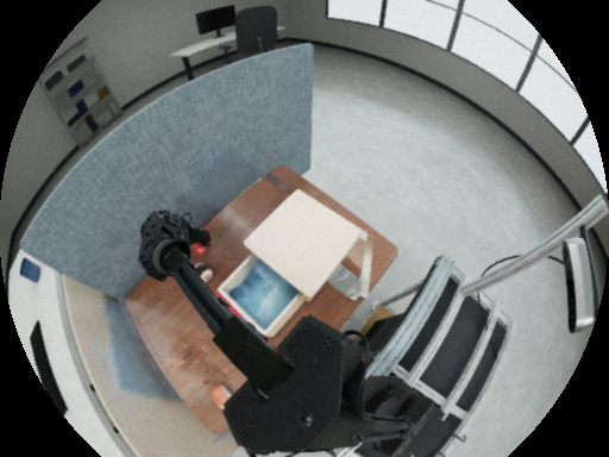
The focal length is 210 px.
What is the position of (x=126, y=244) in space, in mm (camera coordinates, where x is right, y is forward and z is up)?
(-378, 335, -34)

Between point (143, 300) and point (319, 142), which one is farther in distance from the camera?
point (319, 142)

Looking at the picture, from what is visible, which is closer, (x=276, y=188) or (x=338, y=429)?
(x=338, y=429)

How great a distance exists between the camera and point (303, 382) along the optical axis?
9.4 cm

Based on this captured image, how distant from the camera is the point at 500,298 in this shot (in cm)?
100.1

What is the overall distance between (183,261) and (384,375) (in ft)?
1.29

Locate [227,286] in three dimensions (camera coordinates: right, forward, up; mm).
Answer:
(-138, 353, -104)

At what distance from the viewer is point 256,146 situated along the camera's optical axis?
48.1 centimetres

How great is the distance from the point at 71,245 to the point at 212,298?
36.0 cm

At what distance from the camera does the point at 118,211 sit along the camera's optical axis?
284 millimetres

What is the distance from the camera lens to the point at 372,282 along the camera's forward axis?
0.43 metres

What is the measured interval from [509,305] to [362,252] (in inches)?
62.19

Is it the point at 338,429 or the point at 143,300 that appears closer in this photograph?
the point at 338,429

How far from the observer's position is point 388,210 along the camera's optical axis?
1352 mm

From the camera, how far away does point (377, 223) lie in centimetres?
130.2

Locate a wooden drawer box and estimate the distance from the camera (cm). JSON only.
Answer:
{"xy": [297, 251], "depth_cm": 35.3}

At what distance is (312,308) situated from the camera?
1.332ft

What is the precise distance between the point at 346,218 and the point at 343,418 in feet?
1.51
